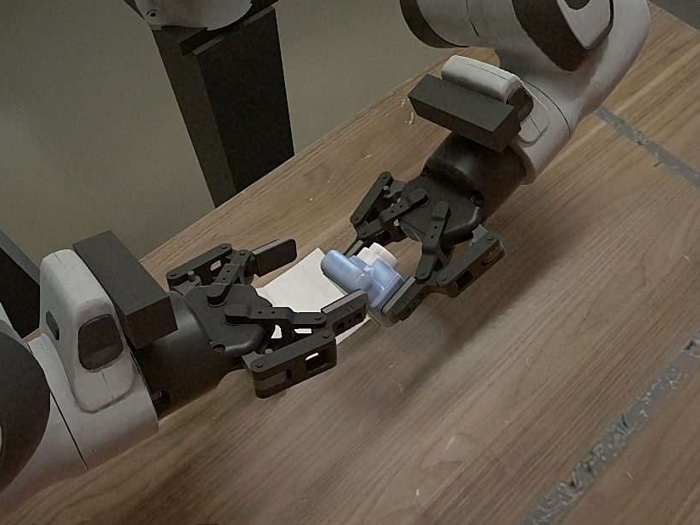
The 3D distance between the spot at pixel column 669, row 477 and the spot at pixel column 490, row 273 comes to 9.9 inches.
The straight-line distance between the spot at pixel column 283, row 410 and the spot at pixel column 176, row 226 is 48.0 inches.
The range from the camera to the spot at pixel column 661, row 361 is 24.6 inches.
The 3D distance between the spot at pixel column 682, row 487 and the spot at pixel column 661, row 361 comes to 4.7 inches.
